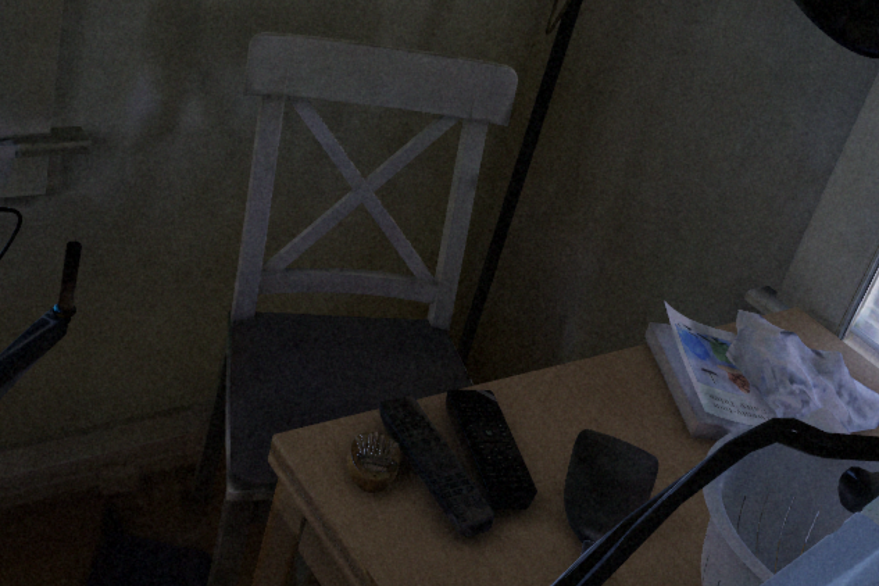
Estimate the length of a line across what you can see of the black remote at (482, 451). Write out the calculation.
True span ≈ 5.8 cm
Edges: (465, 459), (513, 438)
Span in pixels = sqrt((513 - 465)^2 + (459 - 438)^2) = 52 px
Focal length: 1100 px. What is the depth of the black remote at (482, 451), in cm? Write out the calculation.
Distance from the camera = focal length * true span / span in pixels = 1100 * 5.8 / 52 = 122.7 cm
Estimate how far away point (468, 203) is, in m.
1.831
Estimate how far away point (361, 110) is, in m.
2.038
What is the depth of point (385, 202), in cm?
219.6
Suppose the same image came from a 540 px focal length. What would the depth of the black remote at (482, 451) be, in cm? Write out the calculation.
Distance from the camera = focal length * true span / span in pixels = 540 * 5.8 / 52 = 60.2 cm
